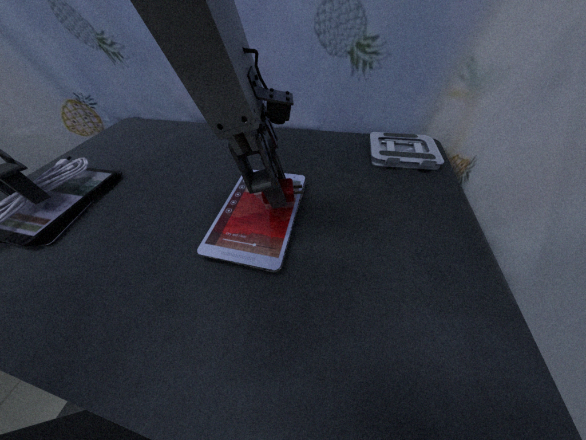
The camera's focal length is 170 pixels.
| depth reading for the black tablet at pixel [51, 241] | 30.3 cm. |
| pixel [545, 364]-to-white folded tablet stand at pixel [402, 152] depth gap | 19.9 cm. |
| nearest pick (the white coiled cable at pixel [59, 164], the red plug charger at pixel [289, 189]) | The red plug charger. |
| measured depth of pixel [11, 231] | 30.3 cm. |
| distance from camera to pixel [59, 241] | 31.1 cm. |
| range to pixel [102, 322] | 22.9 cm. |
